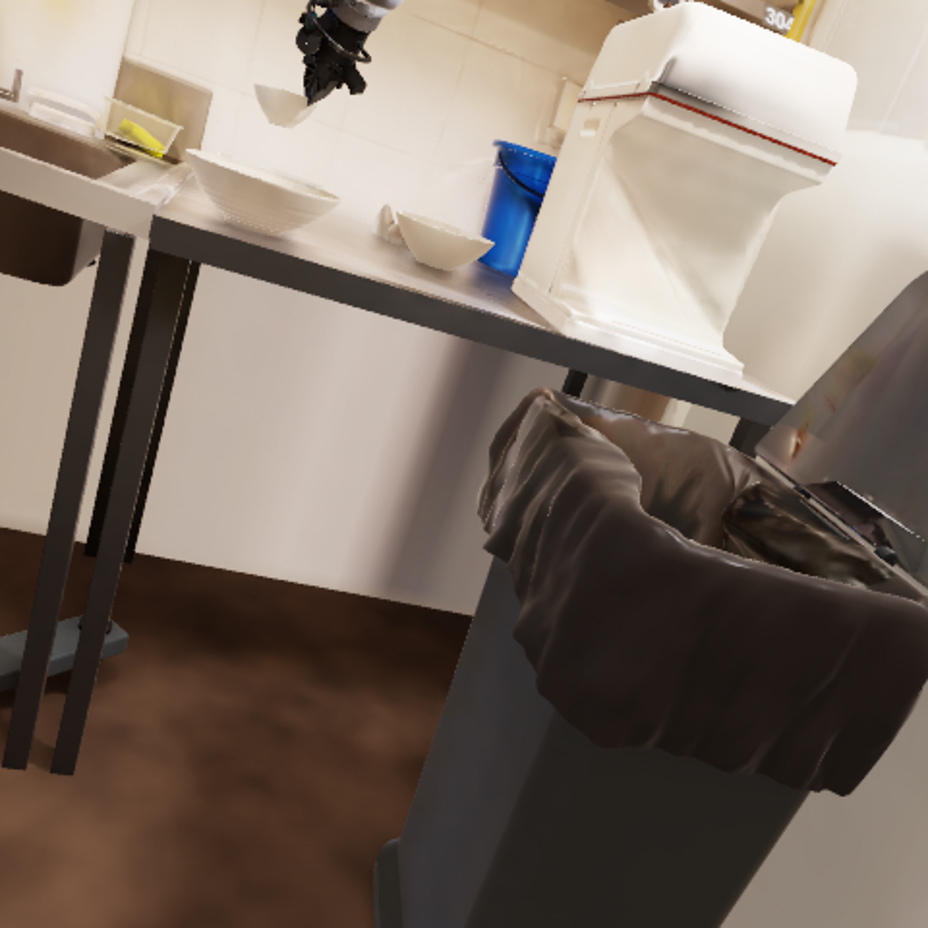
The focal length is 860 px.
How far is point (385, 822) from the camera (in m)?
1.459
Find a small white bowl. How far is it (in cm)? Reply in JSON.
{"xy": [285, 101], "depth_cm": 127.4}
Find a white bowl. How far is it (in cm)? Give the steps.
Pixel: (424, 240)
Endpoints: (402, 233), (479, 258)
Size in pixels = sqrt((479 - 402)**2 + (258 - 233)**2) = 81 px
Actual size ~ 13.5 cm
Depth = focal length * actual size / size in pixels = 860 * 13.5 / 81 = 143.3 cm
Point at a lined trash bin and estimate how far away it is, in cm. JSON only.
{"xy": [648, 604], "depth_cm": 73.7}
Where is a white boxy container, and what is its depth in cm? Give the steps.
Pixel: (673, 232)
Endpoints: (564, 140), (765, 223)
Size in pixels = sqrt((765 - 564)**2 + (223 - 140)**2) = 217 px
Actual size ~ 33.8 cm
Depth = focal length * actual size / size in pixels = 860 * 33.8 / 217 = 134.0 cm
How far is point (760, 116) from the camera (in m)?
1.097
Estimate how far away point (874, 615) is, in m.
0.766
